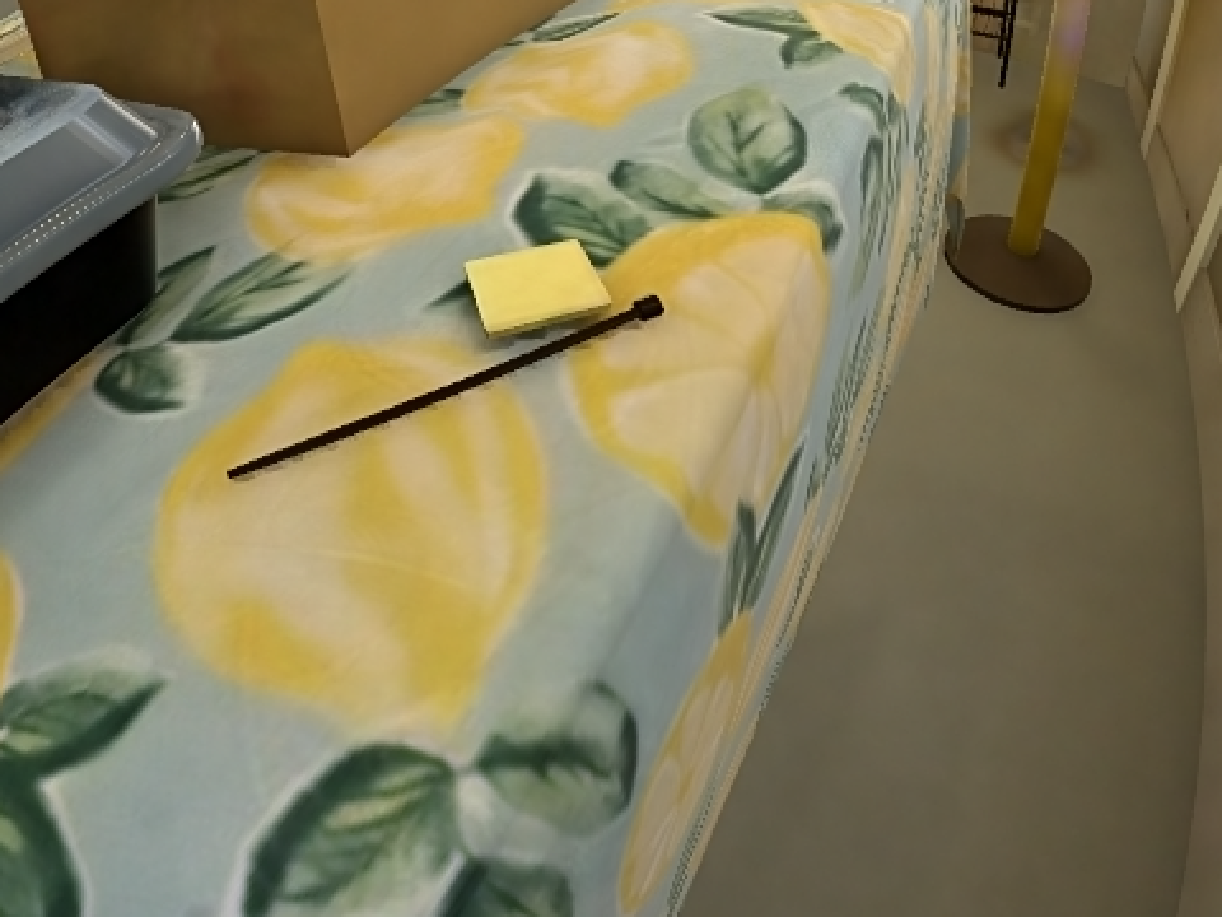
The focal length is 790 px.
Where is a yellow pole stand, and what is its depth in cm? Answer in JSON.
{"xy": [1006, 245], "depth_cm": 137.2}
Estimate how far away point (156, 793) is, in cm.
8.8
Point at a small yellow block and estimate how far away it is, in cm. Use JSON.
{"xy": [520, 284], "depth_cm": 16.0}
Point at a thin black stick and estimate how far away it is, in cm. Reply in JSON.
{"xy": [653, 309], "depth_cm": 15.2}
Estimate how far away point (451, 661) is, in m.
0.103
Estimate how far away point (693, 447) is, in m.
0.130
